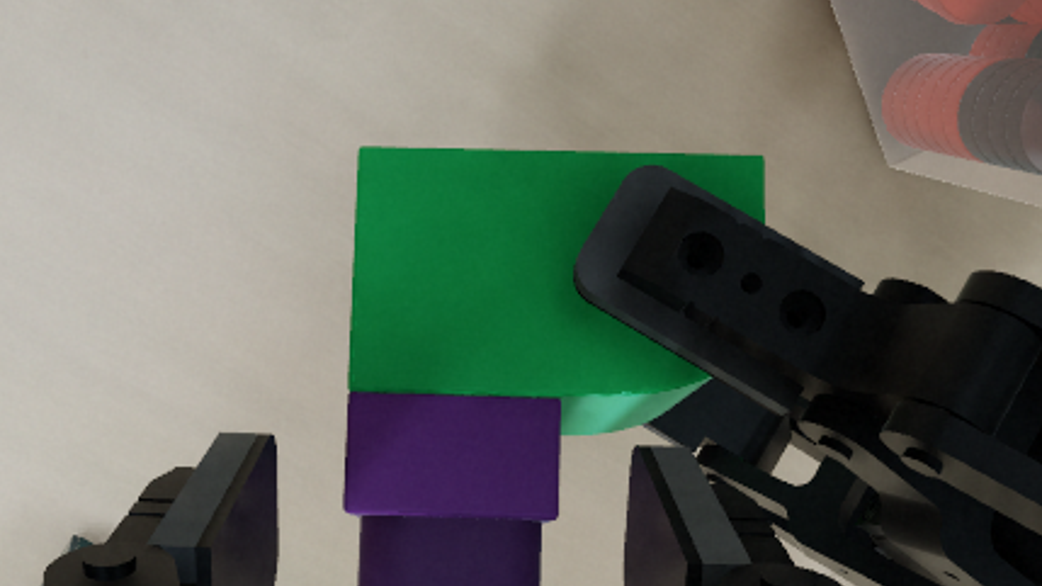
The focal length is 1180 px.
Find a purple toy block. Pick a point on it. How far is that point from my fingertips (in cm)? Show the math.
Where the fingertips would meet: pixel (451, 521), depth: about 15.2 cm
Purple toy block: pixel (428, 533), depth: about 17.4 cm
Forward = object depth - fingertip depth = 17.4 - 15.2 = 2.2 cm
Right of the fingertips: about -0.3 cm
Down from the fingertips: about 0.5 cm
Distance = sqrt(forward^2 + right^2 + down^2) = sqrt(2.2^2 + (-0.3)^2 + 0.5^2) = 2.3 cm
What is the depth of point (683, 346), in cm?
17.0
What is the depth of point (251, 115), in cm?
32.4
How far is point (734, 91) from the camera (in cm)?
33.4
